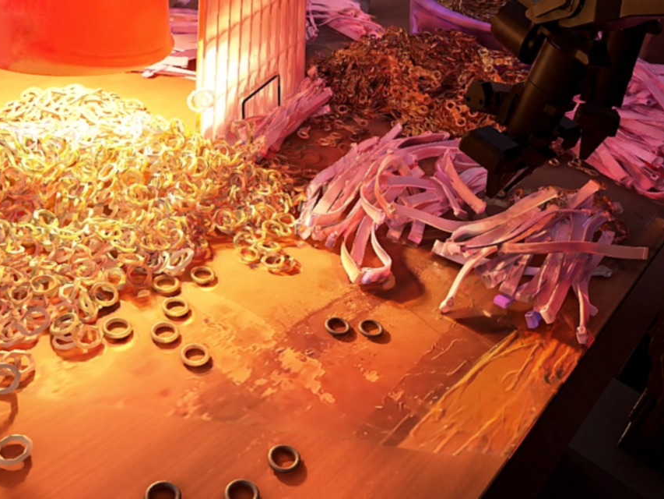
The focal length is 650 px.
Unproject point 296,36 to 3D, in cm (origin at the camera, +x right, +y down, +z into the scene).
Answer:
(-6.0, -36.5, 111.0)

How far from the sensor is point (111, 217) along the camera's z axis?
2.553ft

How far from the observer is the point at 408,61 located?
4.064 ft

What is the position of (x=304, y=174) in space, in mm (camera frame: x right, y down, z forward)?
(-41, -114, 980)

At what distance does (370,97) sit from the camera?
1230mm

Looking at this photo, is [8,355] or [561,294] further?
[561,294]

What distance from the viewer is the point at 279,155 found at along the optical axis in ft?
3.328

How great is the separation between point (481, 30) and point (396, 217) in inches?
22.02

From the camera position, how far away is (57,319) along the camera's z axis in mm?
644

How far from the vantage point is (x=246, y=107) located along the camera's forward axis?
100.9 cm

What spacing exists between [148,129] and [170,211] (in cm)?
12.6

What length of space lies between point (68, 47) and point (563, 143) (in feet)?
1.922

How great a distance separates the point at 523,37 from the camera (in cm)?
71.7

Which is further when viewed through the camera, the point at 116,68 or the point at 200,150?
the point at 200,150

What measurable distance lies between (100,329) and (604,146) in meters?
0.962

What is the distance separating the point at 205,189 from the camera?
2.740 feet

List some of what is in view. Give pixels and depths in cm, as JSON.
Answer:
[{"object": "pink strap", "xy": [313, 222], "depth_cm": 83.3}, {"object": "ring", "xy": [274, 448], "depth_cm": 56.9}]

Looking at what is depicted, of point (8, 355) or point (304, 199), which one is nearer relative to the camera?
point (8, 355)
